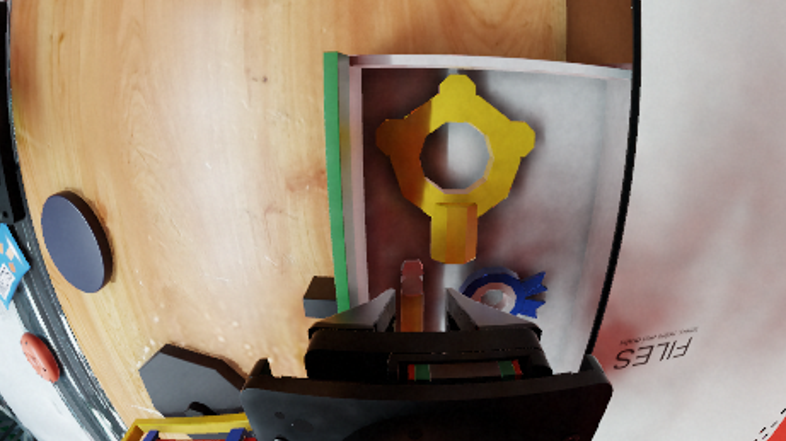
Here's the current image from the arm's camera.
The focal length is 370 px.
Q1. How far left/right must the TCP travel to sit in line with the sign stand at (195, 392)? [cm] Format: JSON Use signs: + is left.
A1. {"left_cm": 17.5}

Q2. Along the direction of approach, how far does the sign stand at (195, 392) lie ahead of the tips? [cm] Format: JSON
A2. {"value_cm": 1.3}

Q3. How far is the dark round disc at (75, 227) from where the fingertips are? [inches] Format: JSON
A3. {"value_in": 9.9}

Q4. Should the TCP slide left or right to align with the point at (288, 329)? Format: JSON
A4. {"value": "left"}

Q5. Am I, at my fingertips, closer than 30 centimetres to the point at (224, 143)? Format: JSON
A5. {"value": true}

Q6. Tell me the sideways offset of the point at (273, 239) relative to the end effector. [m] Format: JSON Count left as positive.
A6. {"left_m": 0.084}

